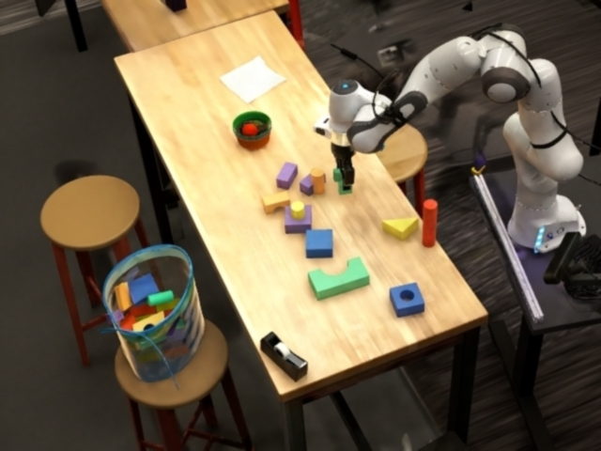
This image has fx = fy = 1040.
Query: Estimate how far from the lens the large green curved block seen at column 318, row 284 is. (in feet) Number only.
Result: 9.2
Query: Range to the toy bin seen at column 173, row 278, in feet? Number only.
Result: 10.3
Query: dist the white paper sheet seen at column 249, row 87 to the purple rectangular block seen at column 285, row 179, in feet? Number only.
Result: 1.6
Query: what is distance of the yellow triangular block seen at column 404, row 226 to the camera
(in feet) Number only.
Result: 9.6
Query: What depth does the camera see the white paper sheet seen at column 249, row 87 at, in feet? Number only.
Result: 11.2
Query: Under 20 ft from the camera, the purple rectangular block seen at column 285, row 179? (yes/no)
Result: Yes
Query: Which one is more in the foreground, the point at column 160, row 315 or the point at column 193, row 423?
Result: point at column 160, row 315
